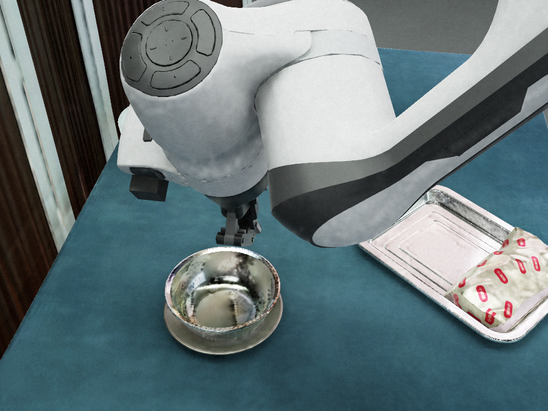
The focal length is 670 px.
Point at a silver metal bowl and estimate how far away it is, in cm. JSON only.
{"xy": [212, 305], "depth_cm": 78.3}
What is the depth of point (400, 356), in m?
0.742
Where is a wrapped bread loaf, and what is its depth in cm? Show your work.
Location: (511, 278)
Endpoints: (487, 256), (526, 299)
Size in the image = √((526 - 487)² + (299 - 256)²) = 58 px
Physical size ≈ 6.8 cm
Distance from the camera = focal length · physical size / size in the image = 670 · 6.8 / 58 = 78.6 cm
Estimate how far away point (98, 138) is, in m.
1.451
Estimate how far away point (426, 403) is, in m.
0.697
